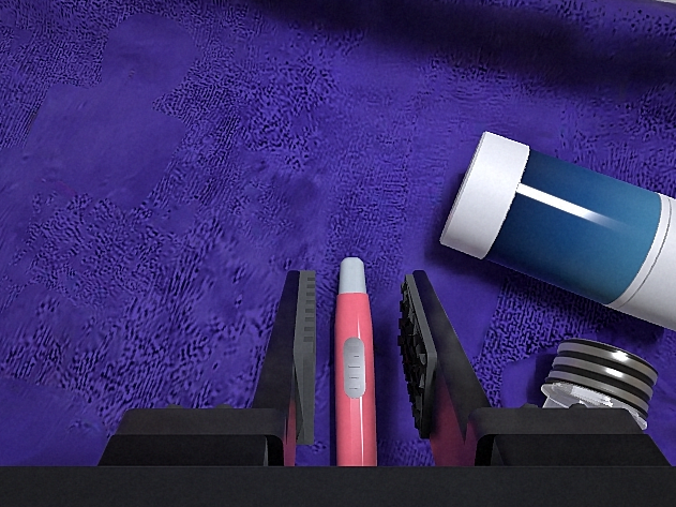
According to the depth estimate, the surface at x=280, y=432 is 90 millimetres from the camera.
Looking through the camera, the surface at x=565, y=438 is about 88 millimetres away.
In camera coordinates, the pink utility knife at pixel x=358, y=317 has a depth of 177 millimetres.
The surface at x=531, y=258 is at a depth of 170 millimetres.
